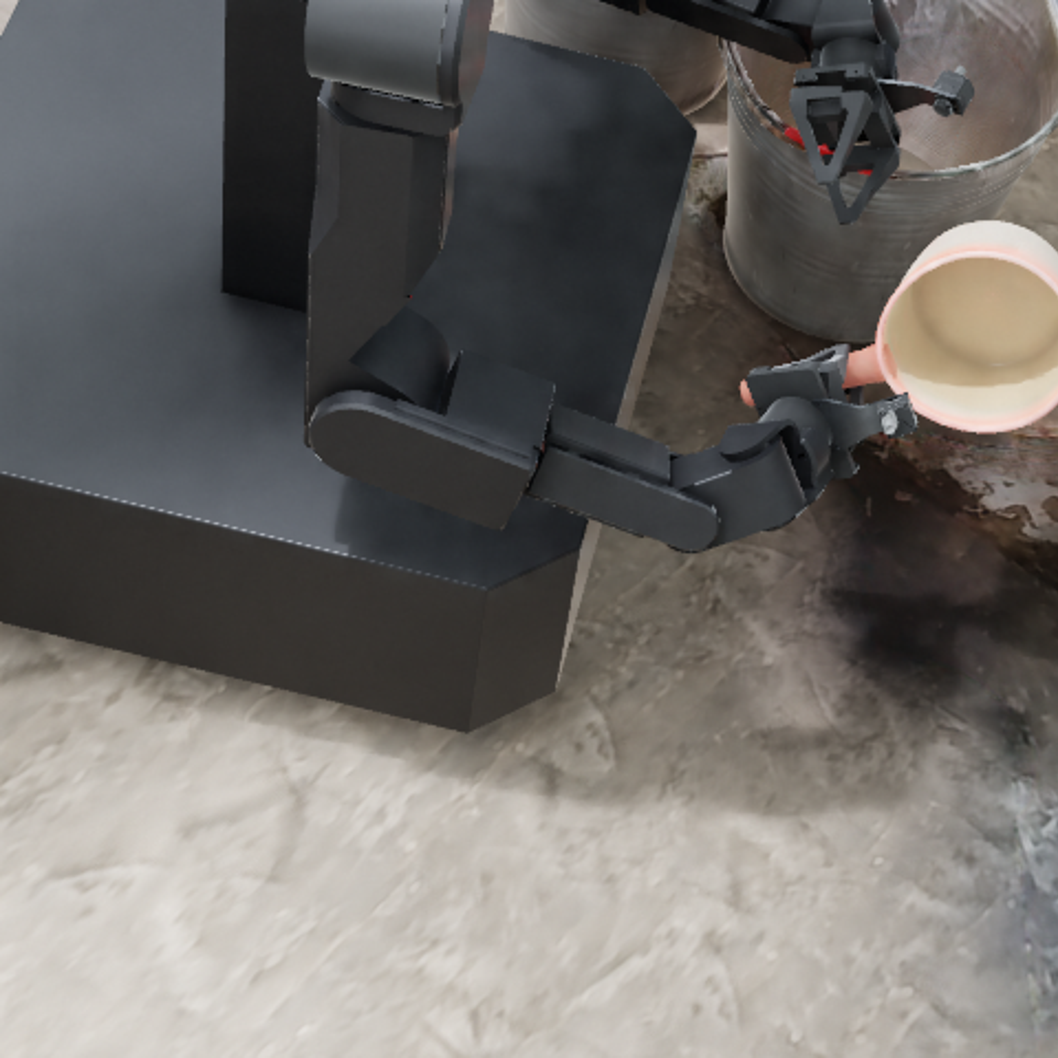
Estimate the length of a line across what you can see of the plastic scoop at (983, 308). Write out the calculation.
Actual size ~ 17.2 cm
Edge pixels: (940, 423), (1015, 225)
Size in the image = sqrt((1015 - 940)**2 + (423 - 225)**2) = 212 px
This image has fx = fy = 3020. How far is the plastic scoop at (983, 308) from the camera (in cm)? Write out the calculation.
Depth = focal length * actual size / size in the image = 3020 * 17.2 / 212 = 245.0 cm
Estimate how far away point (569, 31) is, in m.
2.92
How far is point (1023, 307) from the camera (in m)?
2.51
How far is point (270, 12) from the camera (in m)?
2.24
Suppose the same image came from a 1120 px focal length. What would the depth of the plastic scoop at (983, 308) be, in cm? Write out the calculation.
Depth = focal length * actual size / size in the image = 1120 * 17.2 / 212 = 90.9 cm
